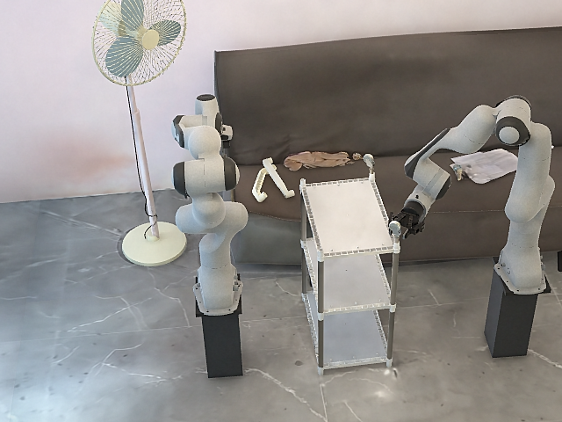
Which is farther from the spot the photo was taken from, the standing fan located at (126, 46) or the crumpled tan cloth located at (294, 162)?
the crumpled tan cloth

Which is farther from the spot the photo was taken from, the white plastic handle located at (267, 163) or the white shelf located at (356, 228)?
the white plastic handle

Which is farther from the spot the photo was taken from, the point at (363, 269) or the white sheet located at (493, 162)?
the white sheet located at (493, 162)

